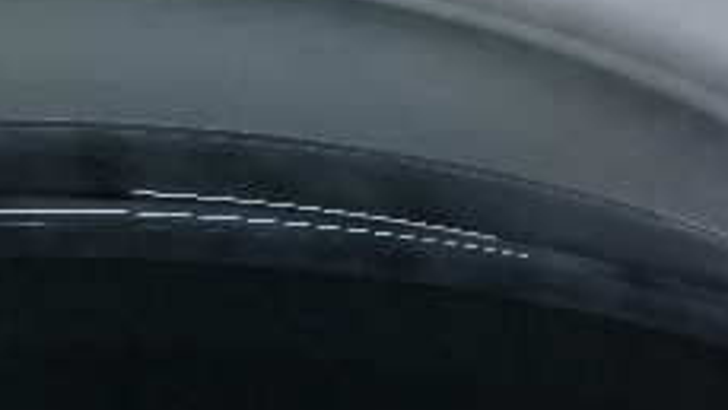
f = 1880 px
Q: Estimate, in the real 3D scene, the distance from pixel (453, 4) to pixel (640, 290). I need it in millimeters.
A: Around 48 millimeters.
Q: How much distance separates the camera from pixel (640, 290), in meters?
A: Close to 0.190 meters.
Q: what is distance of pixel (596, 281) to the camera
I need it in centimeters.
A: Approximately 18.8 centimeters.
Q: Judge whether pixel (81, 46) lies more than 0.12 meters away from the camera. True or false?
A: True
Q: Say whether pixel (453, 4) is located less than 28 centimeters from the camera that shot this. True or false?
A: True
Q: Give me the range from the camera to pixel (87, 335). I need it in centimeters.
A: 17.3 centimeters or so.
